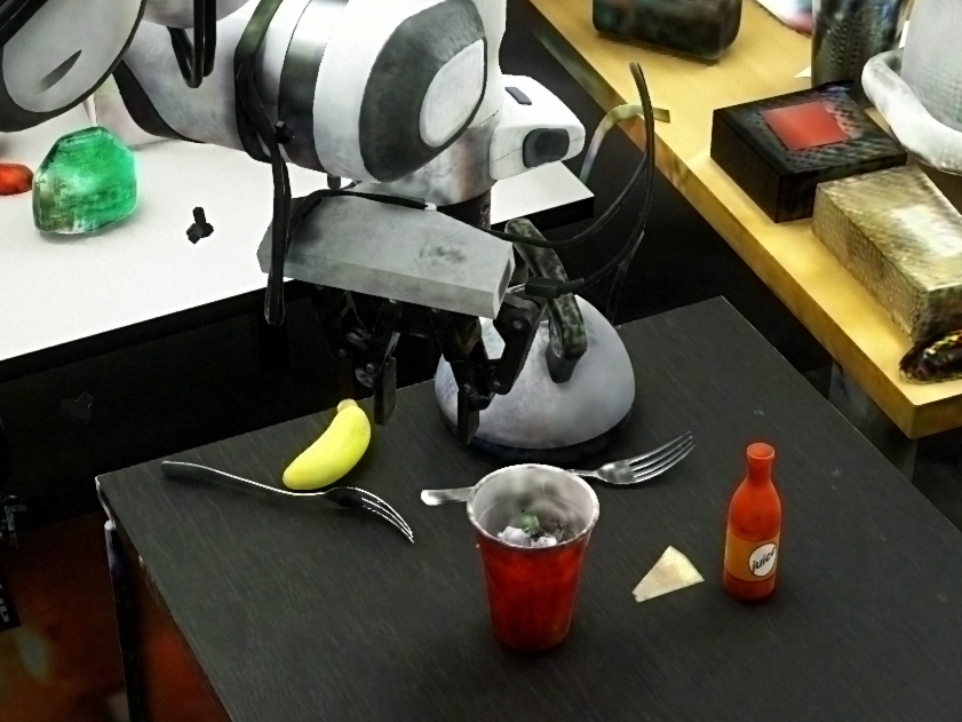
Prompt: Grasp planning: width of the orange bottle located at x=754, y=572? Tell me briefly.
Response: Something like 0.03 m.

Prompt: Estimate the green faceted chunk located at x=97, y=168's real width, not how big it looks in the image. Answer in a sentence.
Response: I'd estimate 0.09 m.

Prompt: Estimate the camera's range to the yellow banana located at x=330, y=467. Tell me briefly.
Response: Depth: 1.58 m.

Prompt: Verify: width of the yellow banana located at x=330, y=467 > 0.067 m? True or false?
Response: False

Prompt: Please tell me the depth of the red cup located at x=515, y=577 as seen from the camera. Answer in a sentence.
Response: It's about 1.41 m away.

Prompt: Estimate depth: the green faceted chunk located at x=97, y=168. Answer in a sentence.
Response: It's about 1.96 m away.

Prompt: Guess how far the orange bottle located at x=754, y=572 is from the lens. Tell me briefly.
Response: Depth: 1.47 m.

